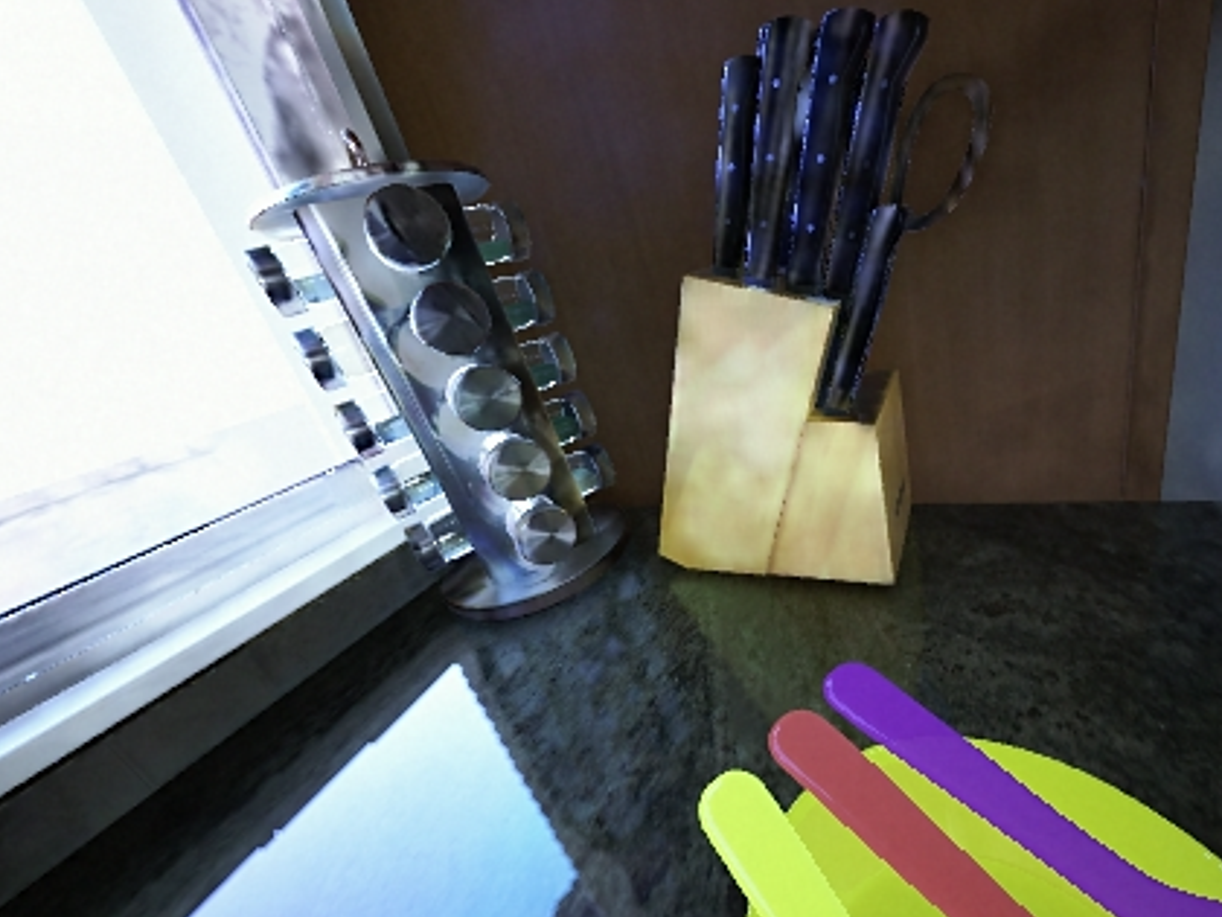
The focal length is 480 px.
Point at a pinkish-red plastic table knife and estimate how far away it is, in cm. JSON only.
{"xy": [821, 769], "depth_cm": 15.0}
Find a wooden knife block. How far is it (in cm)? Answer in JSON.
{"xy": [752, 406], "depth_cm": 29.8}
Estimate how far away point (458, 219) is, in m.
0.346
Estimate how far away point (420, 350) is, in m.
0.346
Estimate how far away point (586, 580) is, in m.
0.404
